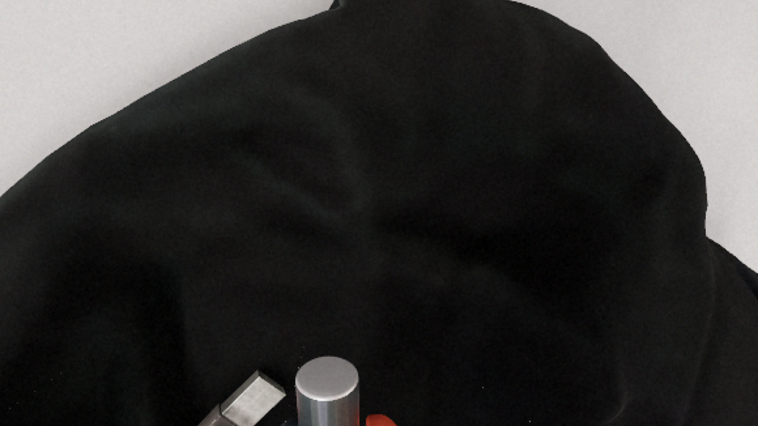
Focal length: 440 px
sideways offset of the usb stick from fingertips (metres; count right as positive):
-0.034
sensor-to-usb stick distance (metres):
0.140
